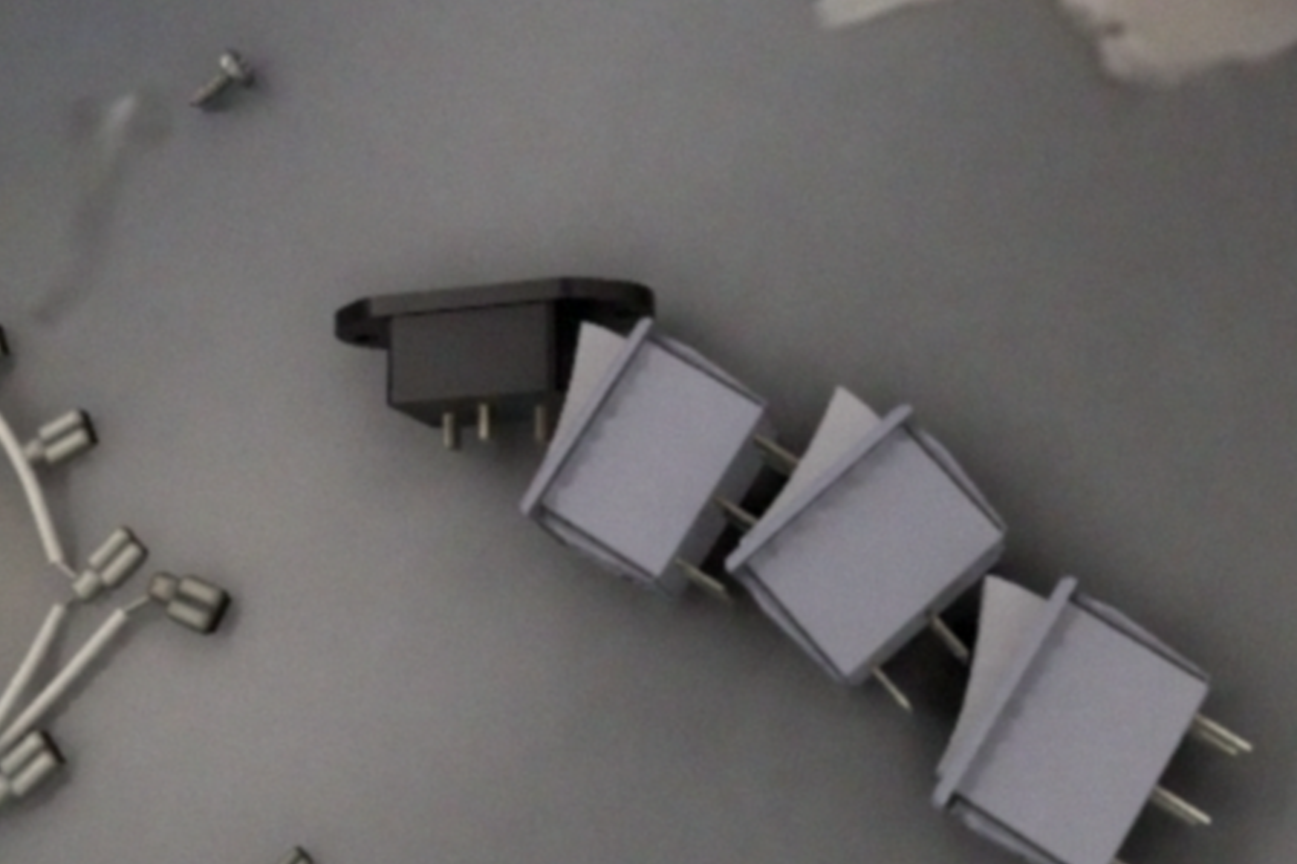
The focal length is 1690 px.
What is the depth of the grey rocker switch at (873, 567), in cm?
20.7
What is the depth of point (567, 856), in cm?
22.7
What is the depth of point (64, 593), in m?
0.261
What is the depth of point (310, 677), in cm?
24.6
